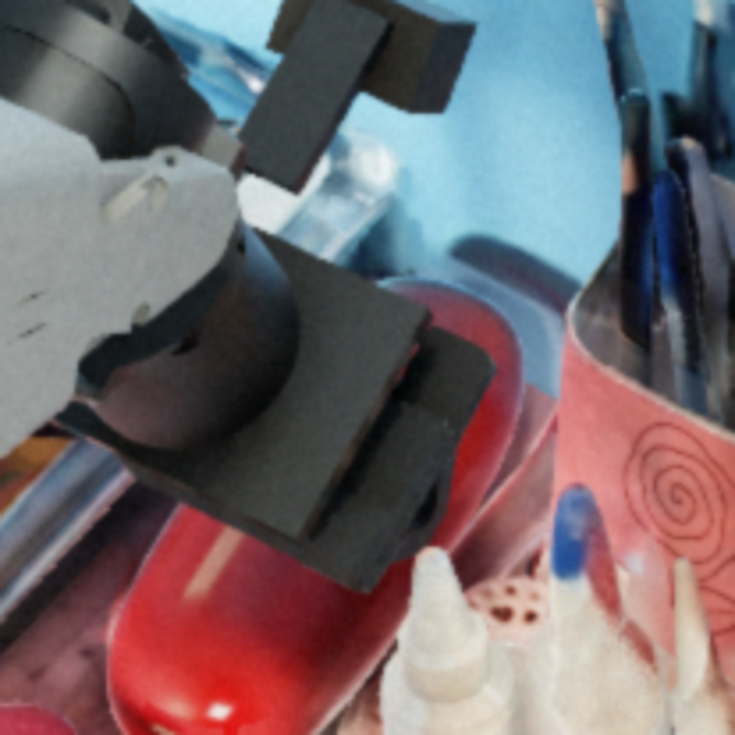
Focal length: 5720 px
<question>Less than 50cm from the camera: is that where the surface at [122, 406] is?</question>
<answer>no</answer>
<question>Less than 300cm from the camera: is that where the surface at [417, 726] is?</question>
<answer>yes</answer>
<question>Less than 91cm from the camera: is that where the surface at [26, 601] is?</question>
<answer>no</answer>
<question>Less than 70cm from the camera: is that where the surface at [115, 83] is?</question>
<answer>no</answer>
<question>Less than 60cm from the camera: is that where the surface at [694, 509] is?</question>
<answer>no</answer>
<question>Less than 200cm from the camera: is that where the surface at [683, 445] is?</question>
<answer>yes</answer>
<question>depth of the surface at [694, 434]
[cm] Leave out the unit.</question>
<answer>145</answer>
